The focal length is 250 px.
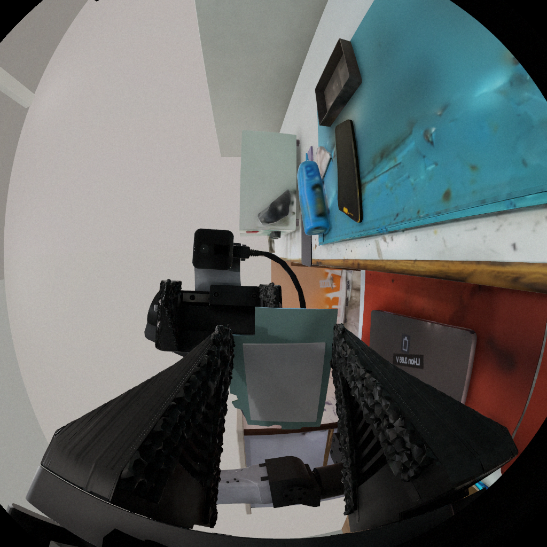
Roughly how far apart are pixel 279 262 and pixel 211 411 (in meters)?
0.21

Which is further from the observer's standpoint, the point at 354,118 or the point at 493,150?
the point at 354,118

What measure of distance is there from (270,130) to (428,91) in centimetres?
81.7

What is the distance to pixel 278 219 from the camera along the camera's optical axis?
1.751 ft

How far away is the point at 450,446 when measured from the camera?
27mm

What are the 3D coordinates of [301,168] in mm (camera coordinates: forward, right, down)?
(387, 46, -176)

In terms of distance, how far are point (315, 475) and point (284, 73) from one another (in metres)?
0.87

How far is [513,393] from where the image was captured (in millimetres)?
97

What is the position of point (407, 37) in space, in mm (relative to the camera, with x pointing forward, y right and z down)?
(118, 115, -201)

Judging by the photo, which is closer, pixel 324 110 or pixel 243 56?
pixel 324 110

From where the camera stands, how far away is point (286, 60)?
437 mm

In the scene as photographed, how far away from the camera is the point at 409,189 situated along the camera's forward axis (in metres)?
0.17

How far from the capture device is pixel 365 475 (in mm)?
60

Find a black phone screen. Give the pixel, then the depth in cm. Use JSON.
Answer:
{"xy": [346, 159], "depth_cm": 27.5}

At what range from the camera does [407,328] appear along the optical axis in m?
0.23

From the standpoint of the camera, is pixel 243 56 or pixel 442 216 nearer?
pixel 442 216

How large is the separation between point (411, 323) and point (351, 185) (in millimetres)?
169

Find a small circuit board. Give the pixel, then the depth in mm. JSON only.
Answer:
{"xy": [277, 377], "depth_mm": 103}

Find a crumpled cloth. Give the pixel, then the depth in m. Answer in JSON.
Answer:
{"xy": [323, 154], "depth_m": 0.354}

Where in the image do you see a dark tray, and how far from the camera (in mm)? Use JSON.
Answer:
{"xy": [337, 88], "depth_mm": 278}

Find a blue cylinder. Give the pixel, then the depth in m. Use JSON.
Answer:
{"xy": [313, 215], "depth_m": 0.354}

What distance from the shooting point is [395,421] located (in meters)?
0.04
